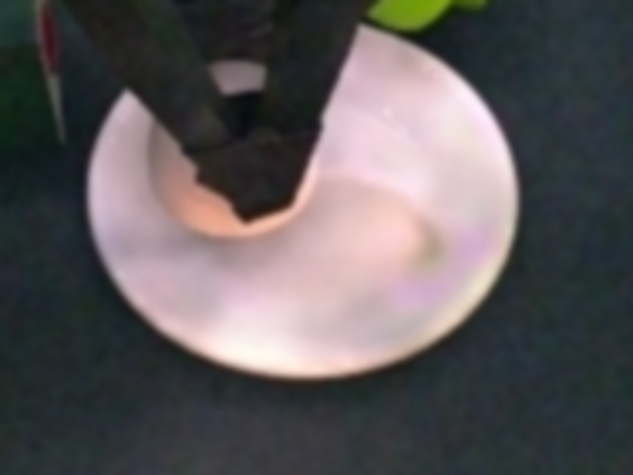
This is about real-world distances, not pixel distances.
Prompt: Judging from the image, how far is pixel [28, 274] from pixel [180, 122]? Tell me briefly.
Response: Best guess: 7.9 cm.

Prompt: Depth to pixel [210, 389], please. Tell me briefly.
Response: Its depth is about 24.4 cm.

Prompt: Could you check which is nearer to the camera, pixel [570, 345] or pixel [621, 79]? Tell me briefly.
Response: Pixel [570, 345] is closer.

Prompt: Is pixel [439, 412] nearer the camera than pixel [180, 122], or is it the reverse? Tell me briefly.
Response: The nearer one is pixel [180, 122].

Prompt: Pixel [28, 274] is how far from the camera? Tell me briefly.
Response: 25.7 cm or so.

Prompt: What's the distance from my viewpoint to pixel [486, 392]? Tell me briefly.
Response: Its depth is about 24.7 cm.

